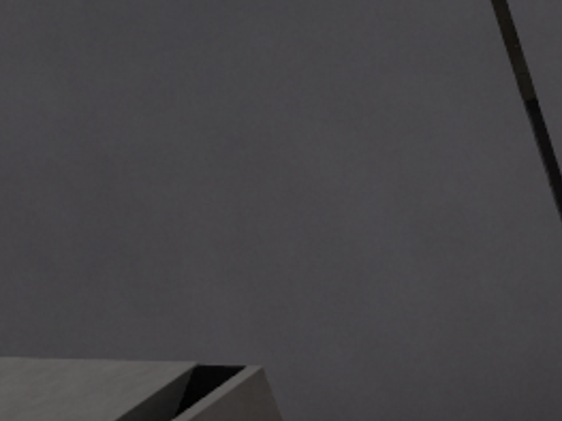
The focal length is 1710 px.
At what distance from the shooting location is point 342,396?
578 millimetres

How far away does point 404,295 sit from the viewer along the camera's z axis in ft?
1.83

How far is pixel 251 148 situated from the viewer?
55.6cm

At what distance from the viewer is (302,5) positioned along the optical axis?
0.53m

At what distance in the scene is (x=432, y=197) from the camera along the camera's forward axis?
0.54m

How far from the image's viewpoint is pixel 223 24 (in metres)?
0.54

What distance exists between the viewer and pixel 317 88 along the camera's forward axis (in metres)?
0.54

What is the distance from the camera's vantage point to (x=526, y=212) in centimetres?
53.2

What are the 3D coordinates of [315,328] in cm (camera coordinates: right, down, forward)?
(1.2, 3.9, 57.2)

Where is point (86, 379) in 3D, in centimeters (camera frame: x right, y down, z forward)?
(-3.6, 3.2, 32.7)

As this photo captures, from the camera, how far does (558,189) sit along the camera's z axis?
529 mm
